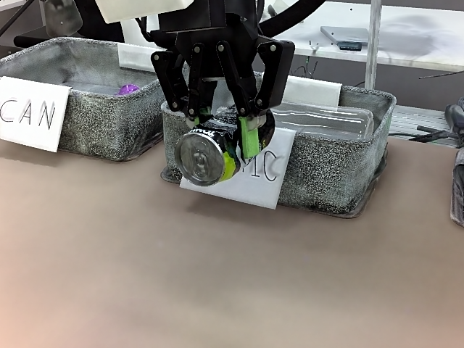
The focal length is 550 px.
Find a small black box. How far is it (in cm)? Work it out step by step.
Pixel: (354, 46)
Opposite edges: (337, 46), (361, 47)
Size in the image = sqrt((361 - 337)^2 + (47 - 46)^2) = 24 px
Real size: about 6.0 cm
Distance = focal length * real size / size in the image = 550 * 6.0 / 24 = 137.5 cm
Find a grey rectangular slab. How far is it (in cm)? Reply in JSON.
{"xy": [347, 32], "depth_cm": 152.9}
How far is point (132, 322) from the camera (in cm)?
52.7
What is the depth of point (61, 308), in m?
0.55
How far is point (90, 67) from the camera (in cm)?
103.2
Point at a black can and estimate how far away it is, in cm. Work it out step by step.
Pixel: (212, 164)
Opposite edges: (179, 170), (237, 138)
Size in the image = sqrt((237 - 179)^2 + (170 - 138)^2) = 66 px
Real size: about 6.1 cm
Distance = focal length * real size / size in the image = 550 * 6.1 / 66 = 50.8 cm
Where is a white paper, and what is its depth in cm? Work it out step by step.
Pixel: (30, 112)
Opposite edges: (26, 145), (36, 81)
Size in the image = sqrt((36 - 26)^2 + (145 - 81)^2) = 65 px
Real size: about 9.4 cm
Distance = focal length * real size / size in the image = 550 * 9.4 / 65 = 79.5 cm
